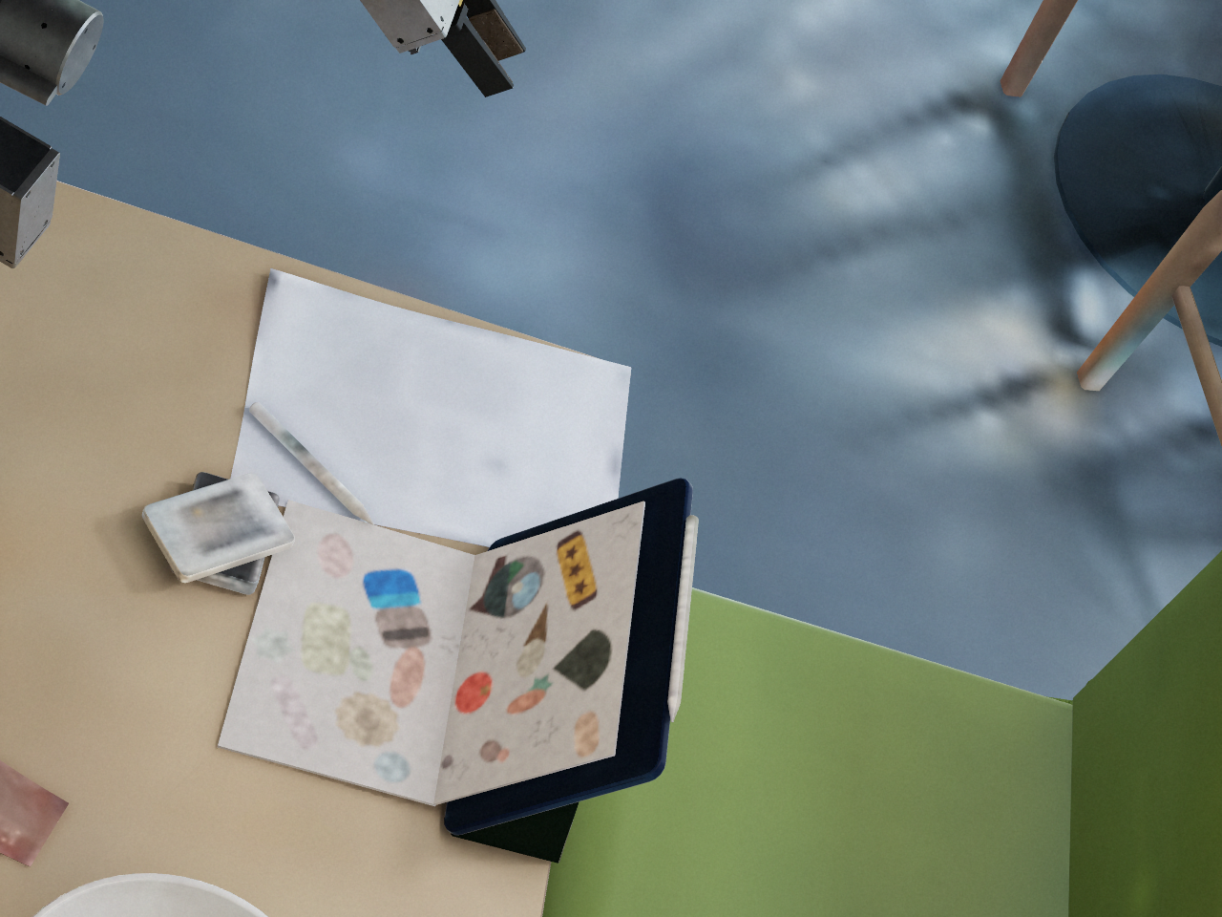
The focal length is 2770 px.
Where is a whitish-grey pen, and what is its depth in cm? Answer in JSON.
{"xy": [352, 506], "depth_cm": 204.3}
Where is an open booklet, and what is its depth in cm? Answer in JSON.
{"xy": [515, 684], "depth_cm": 194.5}
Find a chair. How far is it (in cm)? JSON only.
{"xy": [1107, 360], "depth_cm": 340.1}
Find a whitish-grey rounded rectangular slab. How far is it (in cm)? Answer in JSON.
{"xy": [245, 508], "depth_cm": 199.0}
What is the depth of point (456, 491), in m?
2.094
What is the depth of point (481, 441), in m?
2.131
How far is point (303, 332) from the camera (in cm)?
213.5
